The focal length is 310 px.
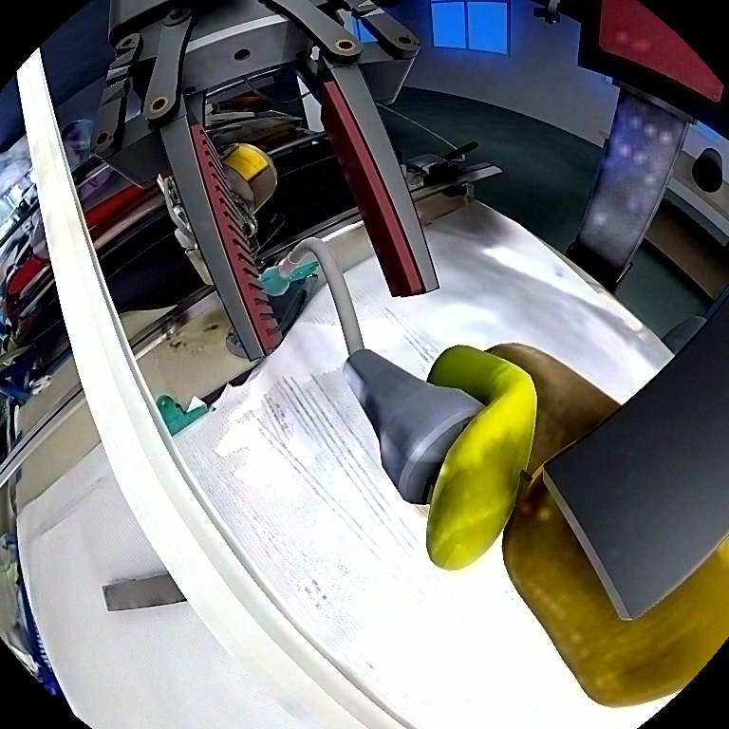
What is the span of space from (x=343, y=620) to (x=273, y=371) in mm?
391

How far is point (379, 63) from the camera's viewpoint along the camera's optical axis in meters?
0.065

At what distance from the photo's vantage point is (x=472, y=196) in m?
0.781

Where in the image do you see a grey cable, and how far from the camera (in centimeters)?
(279, 274), 14.6 centimeters

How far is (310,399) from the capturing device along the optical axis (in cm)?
47.2

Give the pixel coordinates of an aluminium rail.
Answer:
(169, 327)

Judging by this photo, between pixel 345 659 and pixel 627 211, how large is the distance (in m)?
0.900

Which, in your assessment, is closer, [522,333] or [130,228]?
[522,333]

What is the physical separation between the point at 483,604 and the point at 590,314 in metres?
0.528

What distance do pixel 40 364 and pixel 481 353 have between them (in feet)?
3.596

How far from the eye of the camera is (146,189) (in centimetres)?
73.9

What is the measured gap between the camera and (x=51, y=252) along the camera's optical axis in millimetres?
32

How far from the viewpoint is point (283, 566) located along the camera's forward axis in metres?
0.346

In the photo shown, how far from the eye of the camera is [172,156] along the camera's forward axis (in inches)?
2.37

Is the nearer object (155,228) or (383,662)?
(383,662)

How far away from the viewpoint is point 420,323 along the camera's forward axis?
1.710 feet

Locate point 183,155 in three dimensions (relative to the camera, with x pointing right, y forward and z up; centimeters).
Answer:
(-4.8, 6.1, 5.6)

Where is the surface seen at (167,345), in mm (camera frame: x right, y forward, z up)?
(-421, 580, 42)

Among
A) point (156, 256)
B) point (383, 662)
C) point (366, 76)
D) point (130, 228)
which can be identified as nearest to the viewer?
point (366, 76)

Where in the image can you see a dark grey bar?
(133, 593)
